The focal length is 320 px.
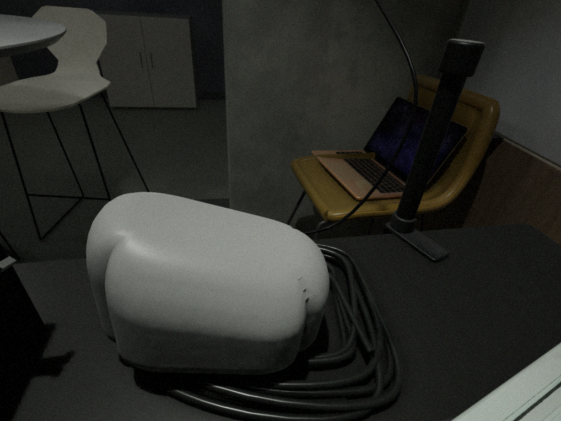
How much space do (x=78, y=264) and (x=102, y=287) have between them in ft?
0.53

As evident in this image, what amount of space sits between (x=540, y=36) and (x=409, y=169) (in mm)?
427

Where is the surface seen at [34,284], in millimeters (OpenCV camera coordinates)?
(-225, 68, 294)

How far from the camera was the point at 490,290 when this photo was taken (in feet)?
1.08

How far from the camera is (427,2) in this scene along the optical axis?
100.1 centimetres

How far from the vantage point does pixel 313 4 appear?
0.95 meters

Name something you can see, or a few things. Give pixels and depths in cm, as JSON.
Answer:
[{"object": "black cable coil", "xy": [272, 392], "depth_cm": 22.2}, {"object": "white case", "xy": [153, 260], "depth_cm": 17.8}, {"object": "high chair", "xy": [39, 97], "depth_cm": 132.6}]

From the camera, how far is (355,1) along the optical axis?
0.97 meters

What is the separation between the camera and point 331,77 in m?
1.09

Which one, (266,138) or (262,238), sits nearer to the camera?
(262,238)

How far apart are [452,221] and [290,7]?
87.0 cm

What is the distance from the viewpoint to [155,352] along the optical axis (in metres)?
0.19

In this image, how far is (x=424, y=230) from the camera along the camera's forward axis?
1274 mm

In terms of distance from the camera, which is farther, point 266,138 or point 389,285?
point 266,138

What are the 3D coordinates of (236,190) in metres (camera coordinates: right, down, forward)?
(-0.175, -0.080, 1.279)

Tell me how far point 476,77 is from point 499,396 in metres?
1.05

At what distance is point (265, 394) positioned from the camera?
0.730ft

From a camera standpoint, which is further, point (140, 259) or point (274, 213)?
point (274, 213)
